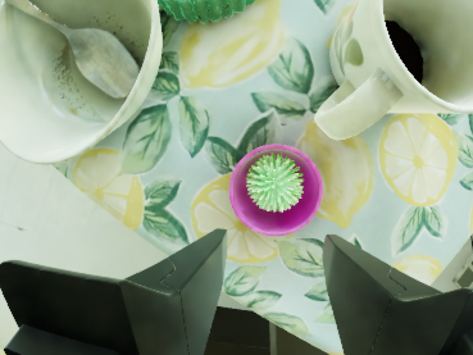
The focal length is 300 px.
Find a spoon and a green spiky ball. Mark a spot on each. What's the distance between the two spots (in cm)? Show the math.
Spoon: at (121, 71), depth ≈ 18.0 cm
Green spiky ball: at (272, 191), depth ≈ 18.2 cm
Offset in the image plane ≈ 13.8 cm
Depth offset = 18.2 − 18.0 = 0.2 cm
Total distance = √(offset in the image plane² + depth offset²) = √(13.8² + 0.2²) = 13.8 cm
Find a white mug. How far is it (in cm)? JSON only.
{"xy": [386, 50], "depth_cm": 10.4}
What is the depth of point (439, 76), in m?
0.170
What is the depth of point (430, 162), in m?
0.212
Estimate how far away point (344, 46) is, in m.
0.152
